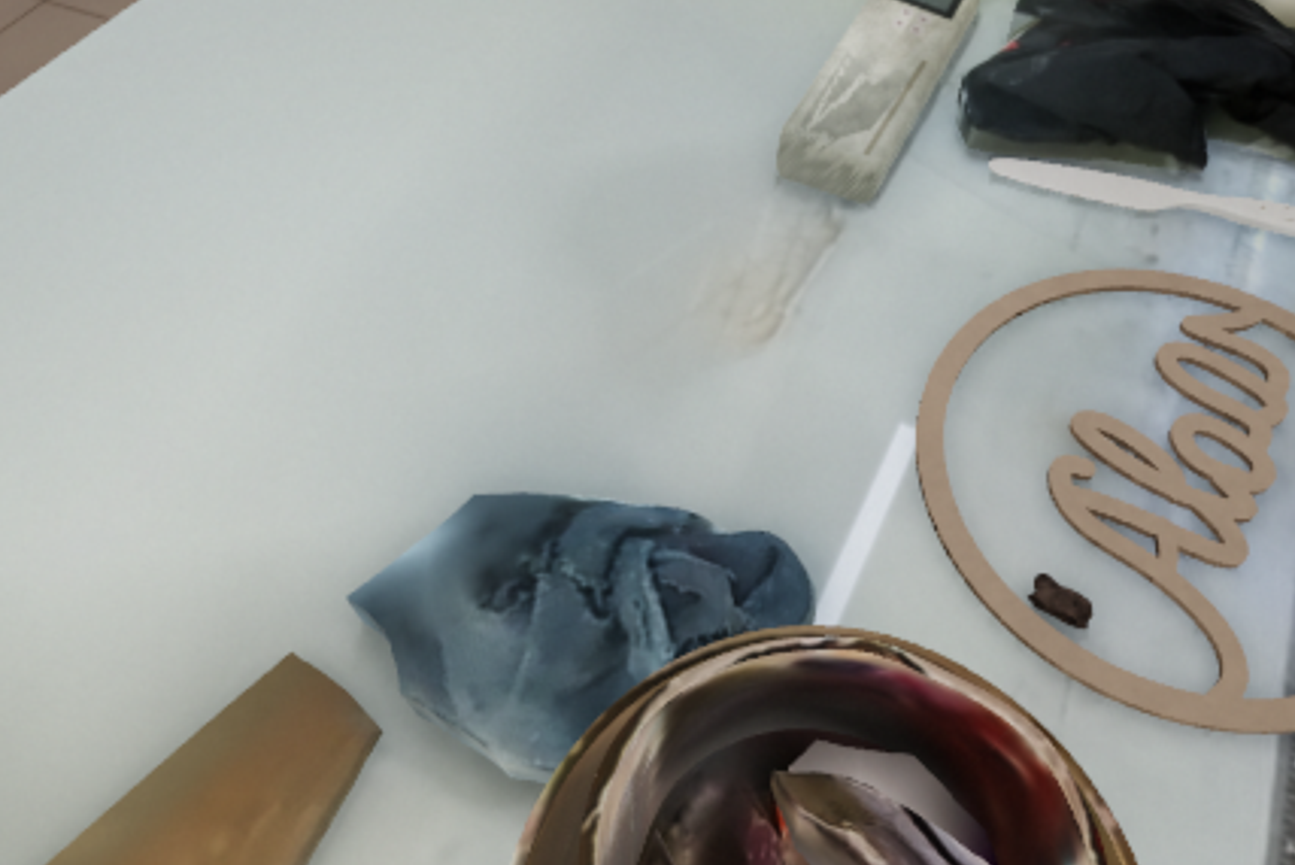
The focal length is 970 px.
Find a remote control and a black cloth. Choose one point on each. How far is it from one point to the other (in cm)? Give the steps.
Remote control: at (938, 7), depth ≈ 46.7 cm
Black cloth: at (1226, 80), depth ≈ 42.1 cm
Gap across the image ≈ 12.6 cm
Depth gap = 46.7 − 42.1 = 4.6 cm
Total distance = √(gap across the image² + depth gap²) = √(12.6² + 4.6²) = 13.4 cm
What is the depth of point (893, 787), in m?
0.197
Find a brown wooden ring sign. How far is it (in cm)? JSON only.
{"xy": [1226, 644], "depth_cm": 30.1}
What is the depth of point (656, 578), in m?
0.277
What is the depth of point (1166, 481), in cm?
33.4
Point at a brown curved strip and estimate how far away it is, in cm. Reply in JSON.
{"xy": [174, 857], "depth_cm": 25.4}
